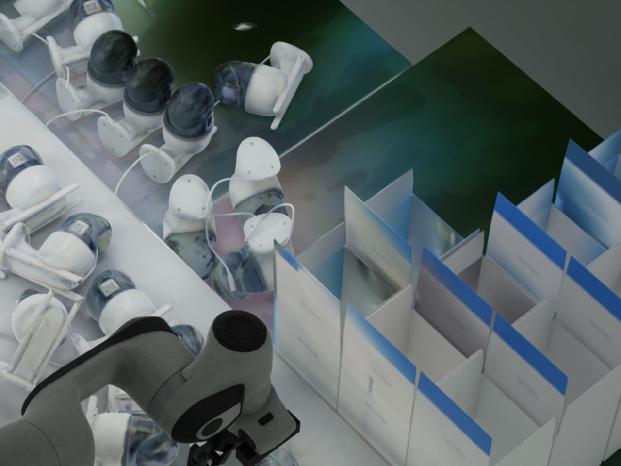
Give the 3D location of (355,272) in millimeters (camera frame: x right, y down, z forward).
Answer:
(71, 62, 3530)

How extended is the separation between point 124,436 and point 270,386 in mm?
484

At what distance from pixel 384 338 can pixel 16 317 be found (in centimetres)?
60.1

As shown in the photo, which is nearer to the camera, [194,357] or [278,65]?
[194,357]

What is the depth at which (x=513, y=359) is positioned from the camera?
329.0 centimetres

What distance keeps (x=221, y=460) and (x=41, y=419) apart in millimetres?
422

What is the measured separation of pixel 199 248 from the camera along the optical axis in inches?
146.14

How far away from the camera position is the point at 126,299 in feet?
11.413

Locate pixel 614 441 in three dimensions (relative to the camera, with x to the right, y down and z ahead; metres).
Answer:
(0.479, 0.328, 3.557)

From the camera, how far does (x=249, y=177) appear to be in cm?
370.8

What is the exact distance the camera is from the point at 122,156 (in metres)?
3.888

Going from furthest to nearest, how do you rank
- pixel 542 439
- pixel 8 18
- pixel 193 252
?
1. pixel 8 18
2. pixel 193 252
3. pixel 542 439

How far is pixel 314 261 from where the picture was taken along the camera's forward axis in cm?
346.5

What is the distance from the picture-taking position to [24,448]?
8.569ft

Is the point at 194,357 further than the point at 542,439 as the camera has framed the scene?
No

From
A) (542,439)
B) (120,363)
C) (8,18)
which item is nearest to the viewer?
(120,363)

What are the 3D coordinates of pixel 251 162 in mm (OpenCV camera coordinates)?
(-97, -117, 3729)

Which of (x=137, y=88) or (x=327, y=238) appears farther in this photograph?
(x=137, y=88)

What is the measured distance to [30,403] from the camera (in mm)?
2724

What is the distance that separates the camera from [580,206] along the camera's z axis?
138.50 inches

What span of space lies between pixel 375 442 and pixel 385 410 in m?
0.114

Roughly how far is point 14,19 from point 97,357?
1337 mm

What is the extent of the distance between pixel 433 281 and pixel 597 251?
0.331m
